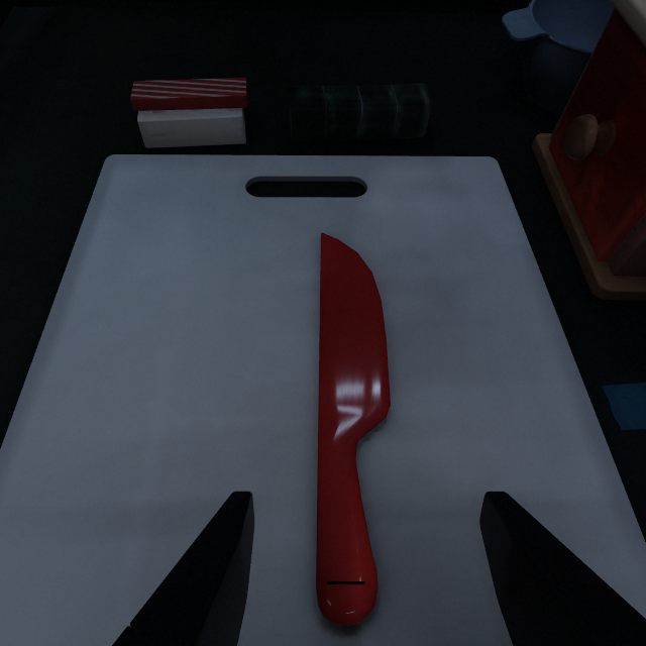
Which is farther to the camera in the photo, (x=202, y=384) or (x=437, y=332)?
(x=437, y=332)

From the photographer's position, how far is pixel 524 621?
8.2cm

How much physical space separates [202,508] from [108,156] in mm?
253

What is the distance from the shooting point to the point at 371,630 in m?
0.17

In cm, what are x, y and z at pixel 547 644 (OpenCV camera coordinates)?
(3.7, 5.3, 7.6)

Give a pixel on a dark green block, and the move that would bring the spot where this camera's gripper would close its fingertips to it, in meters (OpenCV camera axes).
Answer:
(330, 117), offset (-0.005, -0.186, 0.223)

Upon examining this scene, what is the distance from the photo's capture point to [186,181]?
310mm

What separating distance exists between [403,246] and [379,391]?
103 mm

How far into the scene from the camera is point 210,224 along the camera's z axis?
0.29m

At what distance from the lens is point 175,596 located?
0.07 metres

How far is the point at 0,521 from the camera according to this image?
191mm

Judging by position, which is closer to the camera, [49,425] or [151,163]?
[49,425]

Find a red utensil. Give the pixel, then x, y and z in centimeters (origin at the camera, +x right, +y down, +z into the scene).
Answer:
(350,388), at (1.3, 3.2, 22.3)

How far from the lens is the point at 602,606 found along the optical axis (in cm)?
7.0

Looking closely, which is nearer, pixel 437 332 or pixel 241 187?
pixel 437 332

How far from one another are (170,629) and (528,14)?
1.436 ft

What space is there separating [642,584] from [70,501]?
0.24 meters

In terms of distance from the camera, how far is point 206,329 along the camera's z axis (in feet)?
0.81

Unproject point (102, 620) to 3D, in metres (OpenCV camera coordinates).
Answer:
(-0.083, 0.112, 0.173)
